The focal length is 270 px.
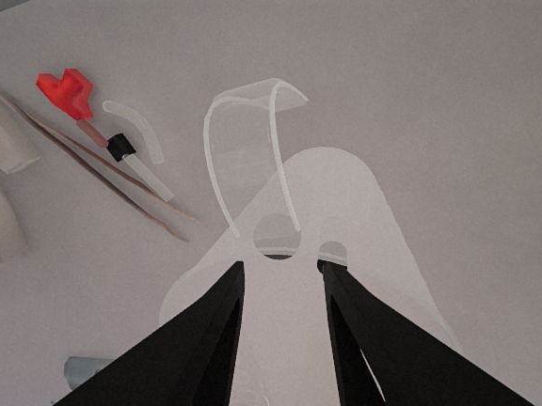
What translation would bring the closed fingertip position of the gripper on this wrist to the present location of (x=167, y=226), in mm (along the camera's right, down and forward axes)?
(-96, -10, 123)

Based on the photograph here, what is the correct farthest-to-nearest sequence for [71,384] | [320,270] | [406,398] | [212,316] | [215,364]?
[71,384]
[320,270]
[215,364]
[212,316]
[406,398]

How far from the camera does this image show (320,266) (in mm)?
161

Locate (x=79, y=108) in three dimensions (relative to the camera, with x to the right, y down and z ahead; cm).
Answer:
(-13.7, -6.8, 19.9)

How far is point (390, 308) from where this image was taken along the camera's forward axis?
0.224ft

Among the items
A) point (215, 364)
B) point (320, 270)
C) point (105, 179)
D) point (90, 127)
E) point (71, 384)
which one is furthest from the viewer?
point (71, 384)

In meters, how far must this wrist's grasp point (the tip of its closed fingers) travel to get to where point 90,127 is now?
0.178

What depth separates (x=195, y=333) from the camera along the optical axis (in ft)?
0.208

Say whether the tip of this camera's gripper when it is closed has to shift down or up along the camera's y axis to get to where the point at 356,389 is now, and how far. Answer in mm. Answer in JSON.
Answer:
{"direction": "down", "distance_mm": 29}

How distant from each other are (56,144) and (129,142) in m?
0.060

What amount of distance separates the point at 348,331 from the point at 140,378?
0.225 ft

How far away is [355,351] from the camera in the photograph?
8.9 centimetres

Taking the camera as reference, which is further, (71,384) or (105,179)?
(71,384)

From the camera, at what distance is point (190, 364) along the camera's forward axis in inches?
2.16

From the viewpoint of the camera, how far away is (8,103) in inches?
8.45

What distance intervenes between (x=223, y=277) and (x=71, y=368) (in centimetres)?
44.0

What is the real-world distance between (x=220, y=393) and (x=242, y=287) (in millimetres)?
36

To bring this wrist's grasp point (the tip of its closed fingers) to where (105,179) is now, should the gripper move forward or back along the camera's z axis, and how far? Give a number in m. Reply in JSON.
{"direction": "forward", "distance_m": 0.112}

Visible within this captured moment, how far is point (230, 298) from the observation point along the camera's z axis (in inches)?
3.42

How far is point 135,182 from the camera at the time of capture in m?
0.219

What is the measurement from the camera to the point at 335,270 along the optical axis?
0.095m

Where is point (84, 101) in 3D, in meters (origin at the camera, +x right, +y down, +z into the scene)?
(-0.136, -0.074, 0.203)

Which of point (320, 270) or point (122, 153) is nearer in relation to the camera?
point (320, 270)

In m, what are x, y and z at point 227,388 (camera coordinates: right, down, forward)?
(-0.014, 0.061, 0.088)

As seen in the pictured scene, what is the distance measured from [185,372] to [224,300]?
0.091 ft

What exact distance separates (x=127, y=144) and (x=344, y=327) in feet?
0.650
